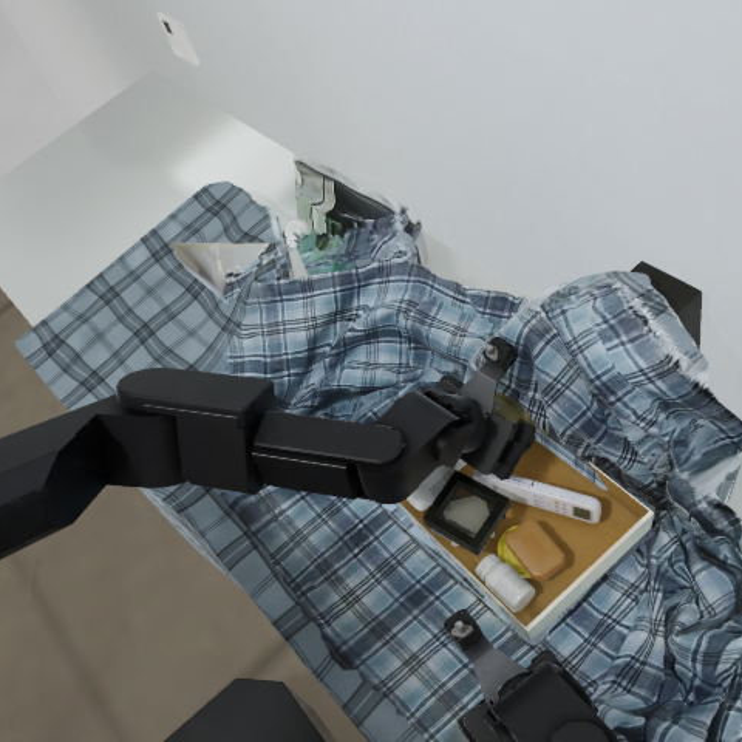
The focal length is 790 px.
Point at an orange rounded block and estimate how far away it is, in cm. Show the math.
Location: (526, 541)
Edges: (516, 527), (553, 573)
Span in pixels = √((553 − 516)² + (573 − 527)²) = 59 px
Actual span ≈ 6.2 cm
Distance = focal length × actual span / span in pixels = 790 × 6.2 / 59 = 83.0 cm
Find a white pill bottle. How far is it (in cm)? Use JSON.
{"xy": [513, 595], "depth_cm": 83.3}
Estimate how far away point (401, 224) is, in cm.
110.8
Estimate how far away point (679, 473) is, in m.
0.779
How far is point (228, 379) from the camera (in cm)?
84.9
